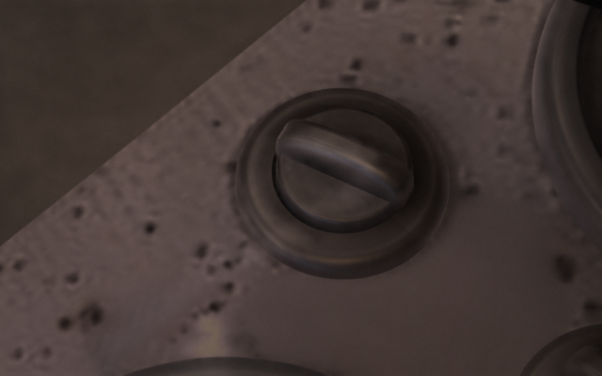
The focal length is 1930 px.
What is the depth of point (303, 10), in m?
0.520
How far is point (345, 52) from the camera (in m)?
0.514
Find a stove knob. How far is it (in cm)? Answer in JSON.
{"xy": [334, 155], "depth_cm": 47.6}
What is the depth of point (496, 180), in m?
0.495
